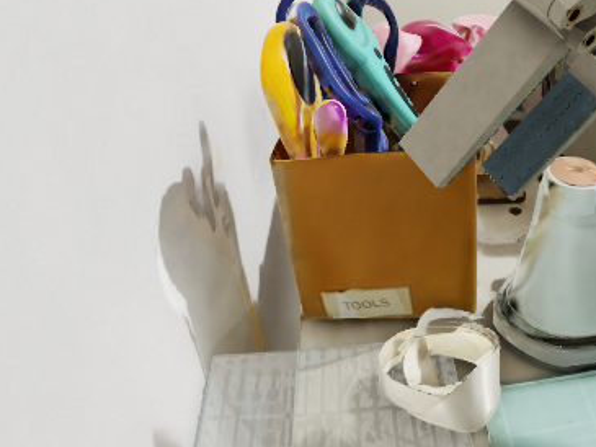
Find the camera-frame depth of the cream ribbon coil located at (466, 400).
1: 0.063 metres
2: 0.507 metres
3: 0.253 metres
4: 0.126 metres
3
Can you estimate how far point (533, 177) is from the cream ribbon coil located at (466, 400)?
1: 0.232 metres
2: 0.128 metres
2
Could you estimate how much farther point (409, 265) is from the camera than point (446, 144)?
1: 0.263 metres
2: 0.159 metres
2
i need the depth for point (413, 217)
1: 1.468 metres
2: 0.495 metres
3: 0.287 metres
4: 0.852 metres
3
